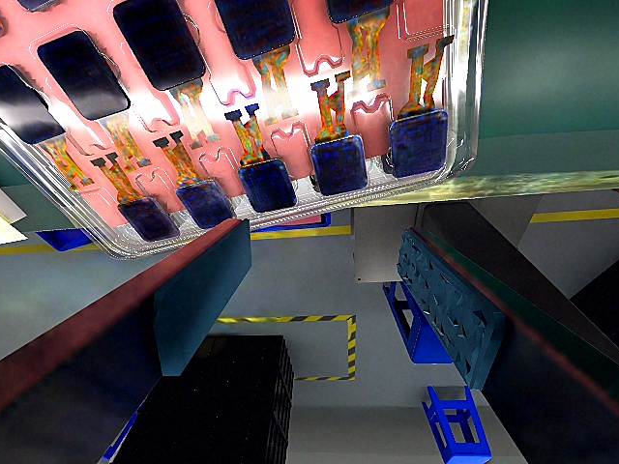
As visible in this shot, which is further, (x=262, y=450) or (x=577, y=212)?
(x=262, y=450)

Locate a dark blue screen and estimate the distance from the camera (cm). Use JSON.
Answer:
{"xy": [42, 126], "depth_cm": 15.8}

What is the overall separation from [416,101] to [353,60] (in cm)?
4.2

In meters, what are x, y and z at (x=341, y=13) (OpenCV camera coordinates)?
(0.016, -0.106, 0.118)

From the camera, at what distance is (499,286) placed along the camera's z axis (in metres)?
0.05

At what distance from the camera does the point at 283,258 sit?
1.30m

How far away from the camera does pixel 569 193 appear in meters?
1.01

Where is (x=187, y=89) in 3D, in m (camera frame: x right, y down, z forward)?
(-0.070, -0.082, 0.142)

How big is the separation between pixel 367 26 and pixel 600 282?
1.93 metres

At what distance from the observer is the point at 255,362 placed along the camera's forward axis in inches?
62.34

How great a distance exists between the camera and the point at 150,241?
0.21m

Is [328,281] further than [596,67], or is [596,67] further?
[328,281]

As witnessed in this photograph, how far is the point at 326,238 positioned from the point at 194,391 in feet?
4.02

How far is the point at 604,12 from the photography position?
6.36 inches

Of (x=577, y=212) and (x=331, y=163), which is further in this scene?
(x=577, y=212)

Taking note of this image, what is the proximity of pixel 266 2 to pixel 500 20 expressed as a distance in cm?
16.7

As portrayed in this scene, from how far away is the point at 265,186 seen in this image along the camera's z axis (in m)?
0.17

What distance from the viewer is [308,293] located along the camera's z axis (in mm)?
1455
